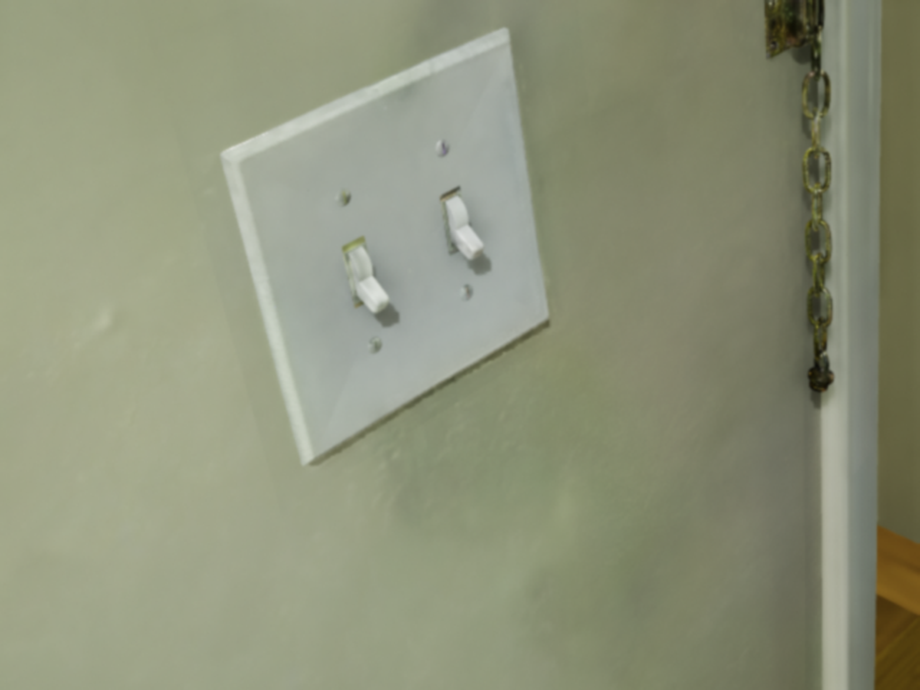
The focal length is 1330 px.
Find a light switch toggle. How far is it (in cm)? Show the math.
Pixel: (473, 247)
Edges: (447, 200), (475, 258)
Span in pixels = √((475 - 447)² + (258 - 200)²) = 64 px
Physical span ≈ 2.4 cm
Distance from the camera = focal length × physical span / span in pixels = 1330 × 2.4 / 64 = 49.9 cm
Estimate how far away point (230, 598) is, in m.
0.49
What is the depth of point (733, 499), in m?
0.70
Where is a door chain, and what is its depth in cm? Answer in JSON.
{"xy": [818, 381], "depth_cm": 68.1}
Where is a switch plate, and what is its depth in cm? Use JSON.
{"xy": [403, 166], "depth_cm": 47.7}
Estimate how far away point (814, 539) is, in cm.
76.7
